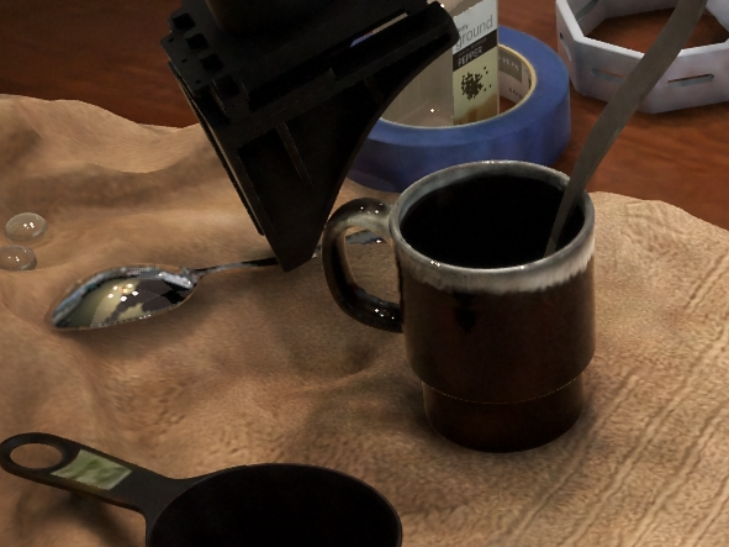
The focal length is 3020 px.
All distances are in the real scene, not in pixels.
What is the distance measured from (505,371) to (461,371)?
16mm

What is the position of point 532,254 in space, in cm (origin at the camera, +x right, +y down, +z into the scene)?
(6.3, -0.7, 113.6)

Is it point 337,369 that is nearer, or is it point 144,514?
point 144,514

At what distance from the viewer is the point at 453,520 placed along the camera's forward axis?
108.0 centimetres

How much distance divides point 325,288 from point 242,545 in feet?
0.526

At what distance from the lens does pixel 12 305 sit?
46.78 inches

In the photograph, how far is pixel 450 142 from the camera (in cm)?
124.5

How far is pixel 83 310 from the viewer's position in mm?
1185

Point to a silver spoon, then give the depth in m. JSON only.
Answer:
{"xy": [690, 3], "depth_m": 1.070}

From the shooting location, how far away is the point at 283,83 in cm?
114.1

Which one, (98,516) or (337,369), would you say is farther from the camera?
(337,369)

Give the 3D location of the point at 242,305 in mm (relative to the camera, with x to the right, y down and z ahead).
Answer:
(-49, 13, 1205)

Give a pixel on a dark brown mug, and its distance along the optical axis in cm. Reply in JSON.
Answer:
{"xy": [491, 296], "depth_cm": 106.6}

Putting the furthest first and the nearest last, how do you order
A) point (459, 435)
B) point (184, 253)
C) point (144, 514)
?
point (184, 253)
point (459, 435)
point (144, 514)

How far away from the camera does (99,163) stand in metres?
1.280

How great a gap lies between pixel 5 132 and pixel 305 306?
0.533 feet

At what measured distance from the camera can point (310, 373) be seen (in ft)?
3.817

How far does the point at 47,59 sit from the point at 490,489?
38.8 centimetres

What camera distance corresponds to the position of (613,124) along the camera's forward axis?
1.083m
